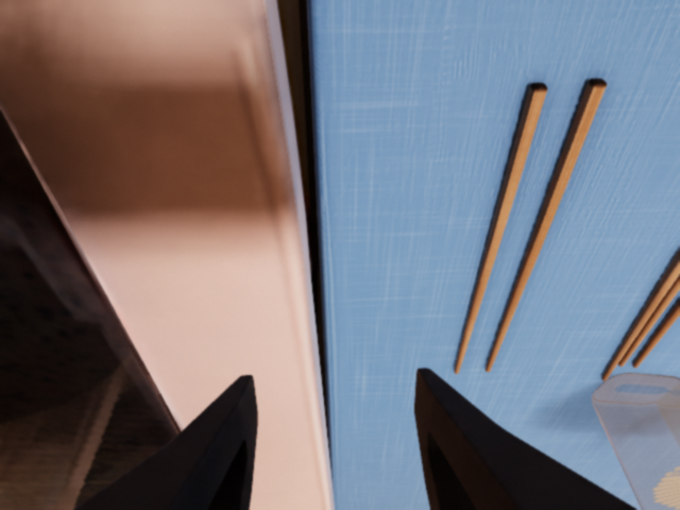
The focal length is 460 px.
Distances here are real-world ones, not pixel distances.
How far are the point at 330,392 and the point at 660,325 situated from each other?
0.835ft

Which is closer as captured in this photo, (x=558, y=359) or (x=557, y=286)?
(x=557, y=286)

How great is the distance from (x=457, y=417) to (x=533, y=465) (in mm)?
18

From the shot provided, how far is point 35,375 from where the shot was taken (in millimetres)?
253

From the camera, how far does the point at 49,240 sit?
0.189 metres

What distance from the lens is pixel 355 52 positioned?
19.5 cm

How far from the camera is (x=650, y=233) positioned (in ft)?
0.888

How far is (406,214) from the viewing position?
0.255 m

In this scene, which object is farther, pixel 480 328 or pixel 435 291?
pixel 480 328

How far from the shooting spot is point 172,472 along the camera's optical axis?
0.066m

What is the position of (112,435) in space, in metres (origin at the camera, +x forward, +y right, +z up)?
(0.302, -0.151, -0.119)

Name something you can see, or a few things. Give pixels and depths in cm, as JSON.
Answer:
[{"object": "brown wooden chopstick", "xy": [499, 219], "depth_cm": 25.2}]

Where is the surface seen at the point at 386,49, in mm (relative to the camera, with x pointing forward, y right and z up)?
(194, 20, 87)

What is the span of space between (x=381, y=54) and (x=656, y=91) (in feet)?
0.425

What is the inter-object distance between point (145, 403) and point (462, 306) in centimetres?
21.2

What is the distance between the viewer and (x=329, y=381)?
0.373 meters

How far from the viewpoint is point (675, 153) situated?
0.234m

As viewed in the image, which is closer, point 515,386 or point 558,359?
point 558,359
